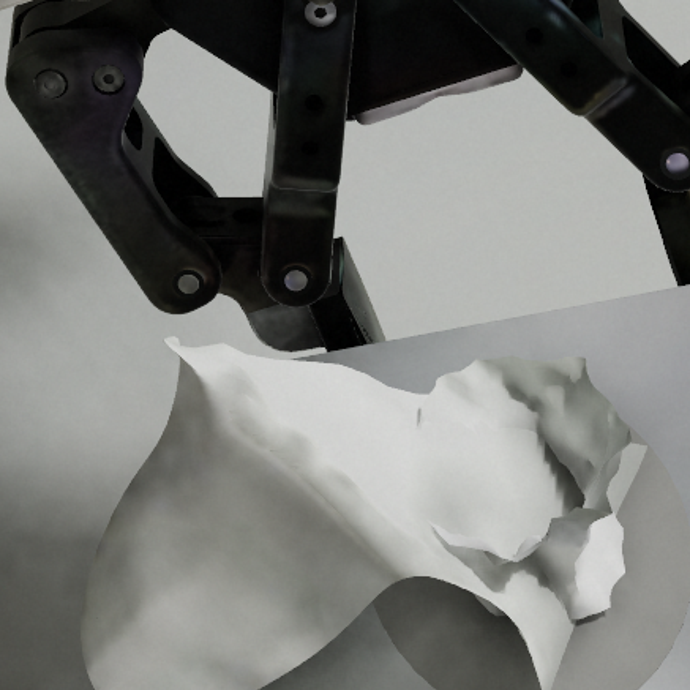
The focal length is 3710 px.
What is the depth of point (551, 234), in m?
0.856
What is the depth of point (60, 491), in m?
0.831
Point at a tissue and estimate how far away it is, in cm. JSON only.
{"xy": [286, 523], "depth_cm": 59.5}
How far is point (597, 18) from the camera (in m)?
0.650
